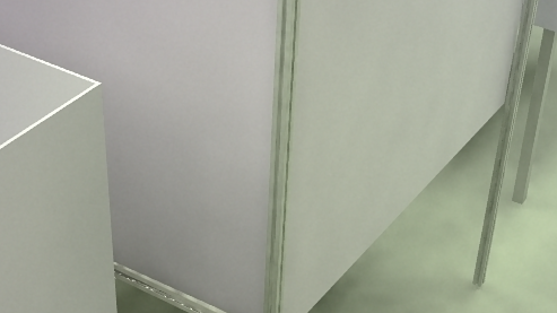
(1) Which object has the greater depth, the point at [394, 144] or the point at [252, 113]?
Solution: The point at [394, 144] is more distant.
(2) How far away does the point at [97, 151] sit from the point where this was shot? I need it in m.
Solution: Roughly 1.59 meters.
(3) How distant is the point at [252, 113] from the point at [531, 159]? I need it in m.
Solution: approx 2.01 meters
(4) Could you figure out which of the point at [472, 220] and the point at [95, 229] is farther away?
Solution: Farther: the point at [472, 220]
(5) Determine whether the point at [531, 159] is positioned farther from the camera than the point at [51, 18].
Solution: yes
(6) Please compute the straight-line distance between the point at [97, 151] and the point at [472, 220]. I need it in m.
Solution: Just about 2.51 meters.
